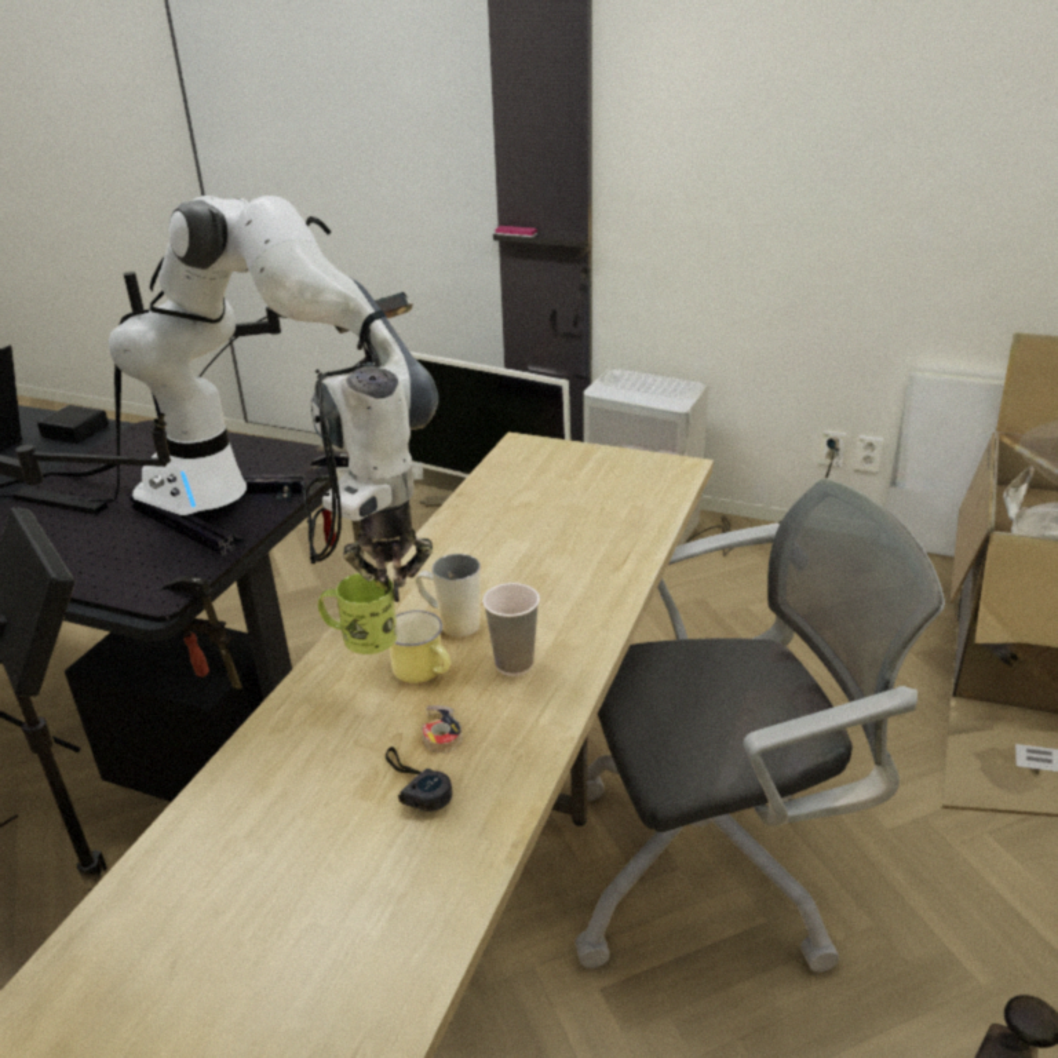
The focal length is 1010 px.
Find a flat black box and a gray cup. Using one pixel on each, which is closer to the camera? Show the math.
Flat black box: at (86, 420), depth ≈ 235.6 cm
Gray cup: at (521, 601), depth ≈ 168.1 cm
Comparison: 168.1 < 235.6
Closer: gray cup
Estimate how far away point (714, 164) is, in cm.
292.2
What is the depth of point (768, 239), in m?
2.966
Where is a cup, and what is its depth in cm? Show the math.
Position in the image: (463, 588)
Edges: (448, 555), (448, 635)
Apparent span = 635 - 555 = 80 px
Actual span ≈ 14.0 cm
Depth = focal length * actual span / apparent span = 1010 * 14.0 / 80 = 176.8 cm
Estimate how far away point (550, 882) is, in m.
2.144
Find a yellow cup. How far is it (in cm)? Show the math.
Position in the image: (418, 649)
Edges: (409, 611), (425, 681)
Apparent span = sqrt((425 - 409)^2 + (681 - 611)^2) = 72 px
Actual span ≈ 12.2 cm
Depth = focal length * actual span / apparent span = 1010 * 12.2 / 72 = 171.1 cm
